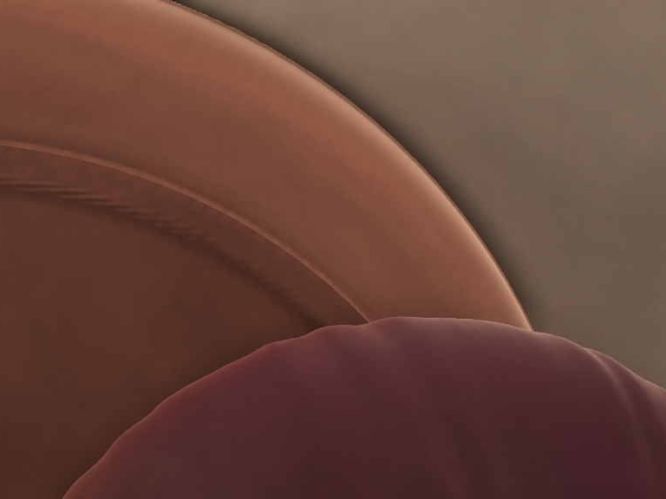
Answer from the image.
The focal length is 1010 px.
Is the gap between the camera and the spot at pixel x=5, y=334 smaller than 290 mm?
yes
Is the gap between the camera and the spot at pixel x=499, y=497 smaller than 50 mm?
no
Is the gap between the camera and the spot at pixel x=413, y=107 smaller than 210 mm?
yes
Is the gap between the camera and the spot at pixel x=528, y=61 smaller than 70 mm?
no
